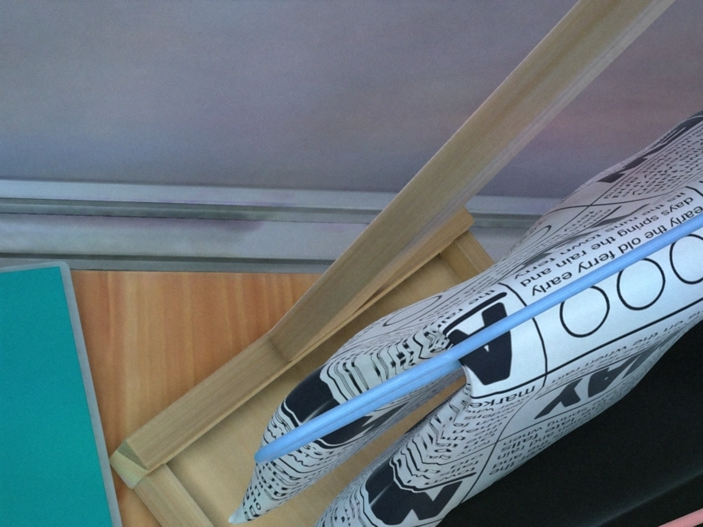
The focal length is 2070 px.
**Question:** From the camera, how far is the blue hanger at (381, 393)? Give it in millimetres.
**Answer:** 638 mm

**Question:** How big is the depth gap between the surface at (686, 365) and the surface at (673, 270)? Give it in millimetres.
**Answer:** 135 mm

**Question:** Could you estimate how far the surface at (478, 122) is from the camera? Give it in millimetres.
**Answer:** 760 mm

**Question:** Nearer to camera: the surface at (347, 15), or the surface at (639, 418)?
**Answer:** the surface at (639, 418)

**Question:** The surface at (453, 143) is how far from the camera? Give it in millimetres.
**Answer:** 781 mm

**Question:** From where this photo was taken, how far away is the surface at (674, 207)? Give it in millimetres.
**Answer:** 712 mm

